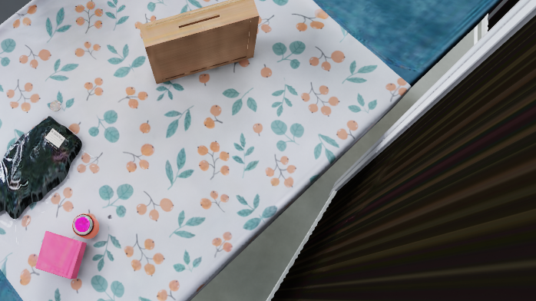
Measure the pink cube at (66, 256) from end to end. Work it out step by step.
True span ~ 8.4 cm
Edge pixels: (40, 249), (81, 261)
Span in pixels = sqrt((81 - 40)**2 + (261 - 249)**2) = 43 px
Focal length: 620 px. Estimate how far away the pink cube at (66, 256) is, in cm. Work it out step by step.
Depth = focal length * true span / span in pixels = 620 * 8.4 / 43 = 121.1 cm
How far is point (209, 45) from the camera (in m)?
1.237
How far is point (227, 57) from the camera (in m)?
1.327
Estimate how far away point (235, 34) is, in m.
1.221
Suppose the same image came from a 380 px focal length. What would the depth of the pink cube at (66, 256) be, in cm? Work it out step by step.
Depth = focal length * true span / span in pixels = 380 * 8.4 / 43 = 74.2 cm
